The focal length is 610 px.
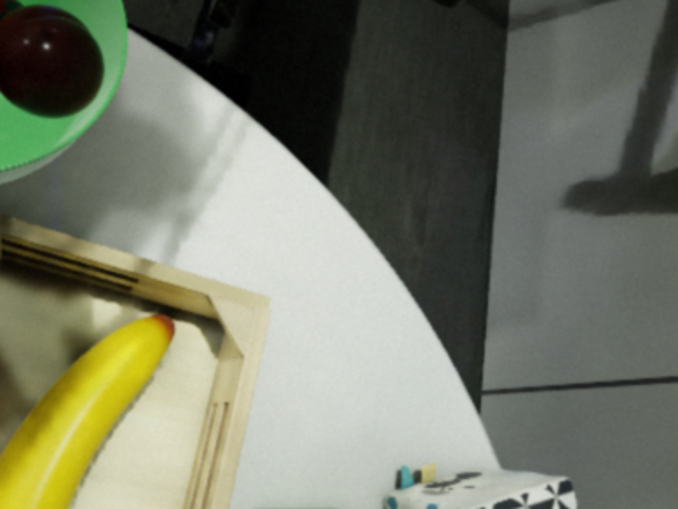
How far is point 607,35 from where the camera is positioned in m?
1.354

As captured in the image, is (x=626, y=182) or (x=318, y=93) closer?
(x=626, y=182)

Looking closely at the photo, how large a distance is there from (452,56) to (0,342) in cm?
147.2

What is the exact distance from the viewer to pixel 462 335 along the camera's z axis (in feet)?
4.561

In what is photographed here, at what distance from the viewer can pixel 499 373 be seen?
1.339m

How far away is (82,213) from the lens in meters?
0.344

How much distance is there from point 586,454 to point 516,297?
378 mm

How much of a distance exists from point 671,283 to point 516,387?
0.379 meters

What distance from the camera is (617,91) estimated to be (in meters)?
1.278

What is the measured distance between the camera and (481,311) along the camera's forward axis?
1433 mm

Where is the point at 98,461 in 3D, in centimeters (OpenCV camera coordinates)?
(-12.5, 10.7, 31.2)

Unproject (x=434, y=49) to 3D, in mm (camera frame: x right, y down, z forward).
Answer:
(240, -516, 1566)

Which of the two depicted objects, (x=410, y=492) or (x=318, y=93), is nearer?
(x=410, y=492)

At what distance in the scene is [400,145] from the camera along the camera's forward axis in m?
1.437

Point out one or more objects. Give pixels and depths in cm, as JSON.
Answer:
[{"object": "yellow banana", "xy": [53, 476], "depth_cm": 27.0}, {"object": "dark fruit", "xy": [44, 61], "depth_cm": 27.4}]

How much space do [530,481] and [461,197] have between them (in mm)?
1171

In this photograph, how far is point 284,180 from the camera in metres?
0.411

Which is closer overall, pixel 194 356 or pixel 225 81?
pixel 194 356
